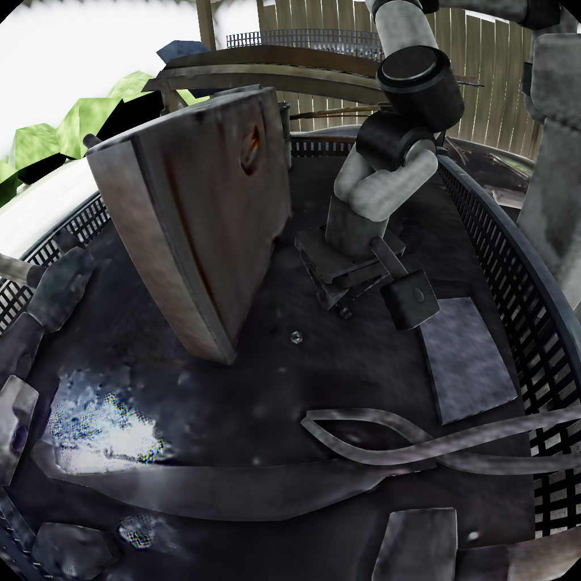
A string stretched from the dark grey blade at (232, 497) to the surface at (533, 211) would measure 53.8 cm.
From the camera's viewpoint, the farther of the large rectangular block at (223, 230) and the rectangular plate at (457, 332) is the rectangular plate.
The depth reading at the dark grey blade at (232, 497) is 18.4 cm.
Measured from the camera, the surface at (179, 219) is 17.5 cm away.
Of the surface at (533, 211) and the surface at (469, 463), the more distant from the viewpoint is the surface at (533, 211).
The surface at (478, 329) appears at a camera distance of 28.7 cm.
